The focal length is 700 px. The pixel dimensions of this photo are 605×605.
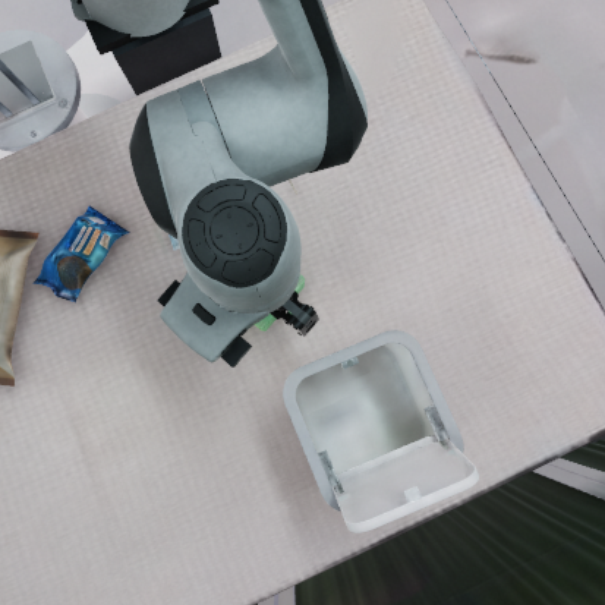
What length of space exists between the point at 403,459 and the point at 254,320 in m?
0.22

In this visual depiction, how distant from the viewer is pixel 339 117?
1.626 ft

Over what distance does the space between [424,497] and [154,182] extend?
0.33 m

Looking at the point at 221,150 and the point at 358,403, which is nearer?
the point at 221,150

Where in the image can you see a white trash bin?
(352,428)

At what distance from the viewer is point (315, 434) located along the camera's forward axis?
0.83 m

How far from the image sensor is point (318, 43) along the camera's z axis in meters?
0.44

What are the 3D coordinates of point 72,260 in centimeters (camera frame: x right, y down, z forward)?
(-27.6, -5.0, 82.2)

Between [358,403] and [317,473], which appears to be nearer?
[317,473]

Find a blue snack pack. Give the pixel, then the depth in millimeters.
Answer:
(82, 252), 824 millimeters

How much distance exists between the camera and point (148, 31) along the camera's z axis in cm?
85.8

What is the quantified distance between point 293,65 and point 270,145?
0.06m

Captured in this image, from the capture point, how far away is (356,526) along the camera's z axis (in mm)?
586

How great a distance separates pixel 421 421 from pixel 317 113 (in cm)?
45.4

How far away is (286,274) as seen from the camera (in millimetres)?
481

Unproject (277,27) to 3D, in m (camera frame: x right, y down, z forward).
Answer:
(-0.015, -0.174, 0.429)

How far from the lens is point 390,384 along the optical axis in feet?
2.76

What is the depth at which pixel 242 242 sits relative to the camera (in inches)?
17.75
